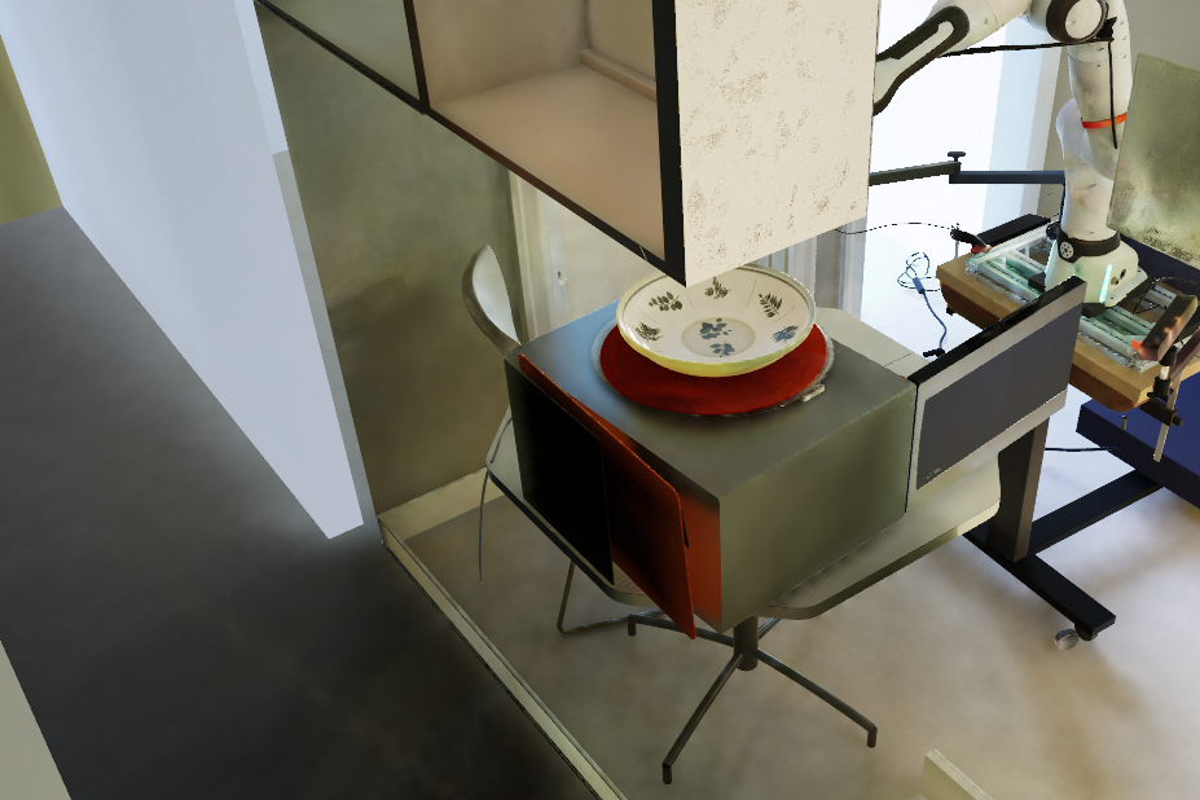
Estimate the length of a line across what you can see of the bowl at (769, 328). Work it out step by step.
Physical size: about 32.1 cm
Edge pixels: (620, 330), (815, 312)
Size in pixels = sqrt((815 - 620)^2 + (330 - 312)^2) = 196 px
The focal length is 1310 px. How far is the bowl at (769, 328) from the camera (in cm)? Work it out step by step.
Distance from the camera = focal length * physical size / size in pixels = 1310 * 32.1 / 196 = 214.5 cm
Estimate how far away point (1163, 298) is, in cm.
275.6
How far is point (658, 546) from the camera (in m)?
2.041
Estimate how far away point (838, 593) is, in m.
2.185
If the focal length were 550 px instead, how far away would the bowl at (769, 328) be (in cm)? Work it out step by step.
Distance from the camera = focal length * physical size / size in pixels = 550 * 32.1 / 196 = 90.1 cm
